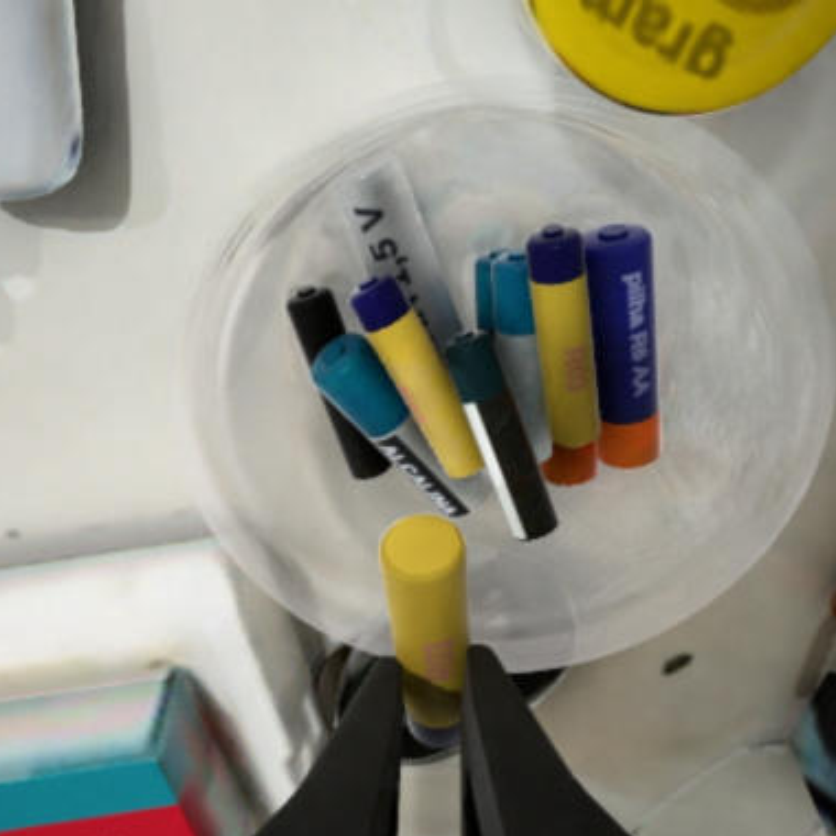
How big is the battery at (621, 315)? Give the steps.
Physical size: about 4.7 cm
Endpoints: (617, 222), (630, 468)
Size in pixels = sqrt((630 - 617)^2 + (468 - 222)^2) = 246 px
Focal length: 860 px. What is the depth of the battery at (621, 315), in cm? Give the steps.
Depth = focal length * physical size / size in pixels = 860 * 4.7 / 246 = 16.4 cm
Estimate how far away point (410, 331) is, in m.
0.153
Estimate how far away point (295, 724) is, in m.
0.195
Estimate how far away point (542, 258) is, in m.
0.141
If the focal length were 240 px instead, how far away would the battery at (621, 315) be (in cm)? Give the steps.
Depth = focal length * physical size / size in pixels = 240 * 4.7 / 246 = 4.6 cm
